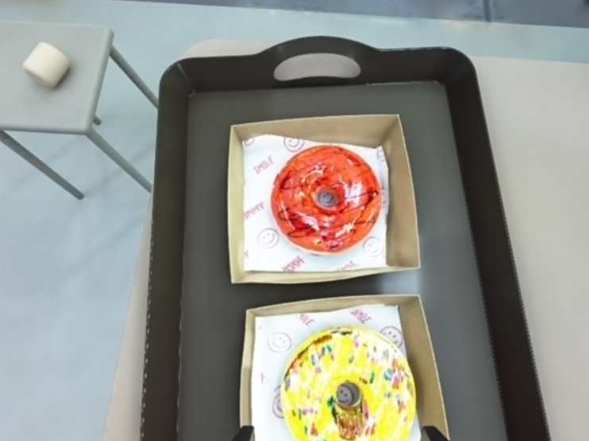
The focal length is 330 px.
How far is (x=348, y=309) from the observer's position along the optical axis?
257 mm

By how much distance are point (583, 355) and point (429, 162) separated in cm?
20.6

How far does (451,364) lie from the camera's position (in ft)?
0.823

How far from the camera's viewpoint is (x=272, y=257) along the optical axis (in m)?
0.280

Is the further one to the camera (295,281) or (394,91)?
(394,91)

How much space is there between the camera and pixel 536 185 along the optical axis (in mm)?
300

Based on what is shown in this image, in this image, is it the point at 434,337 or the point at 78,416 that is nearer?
the point at 434,337

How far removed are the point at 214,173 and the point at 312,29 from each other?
1.452 m

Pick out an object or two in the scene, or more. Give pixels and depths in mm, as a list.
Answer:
- cream-white cylinder (45,59): 858 mm
- red glazed donut (312,178): 274 mm
- yellow donut (382,423): 210 mm
- brown cardboard box (401,179): 278 mm

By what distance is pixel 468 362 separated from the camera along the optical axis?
0.251 m

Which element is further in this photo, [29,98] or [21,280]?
[21,280]

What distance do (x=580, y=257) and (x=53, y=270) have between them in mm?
1475

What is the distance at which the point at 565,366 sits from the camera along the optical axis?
24.8cm

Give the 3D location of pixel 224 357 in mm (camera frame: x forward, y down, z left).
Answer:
(262, 112, 56)

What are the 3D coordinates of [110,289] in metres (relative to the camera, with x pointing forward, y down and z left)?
(1.200, 0.252, 0.649)

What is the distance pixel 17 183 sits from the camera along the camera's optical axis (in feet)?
4.436

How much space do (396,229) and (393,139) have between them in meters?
0.079

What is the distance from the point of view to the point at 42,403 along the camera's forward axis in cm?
108.8
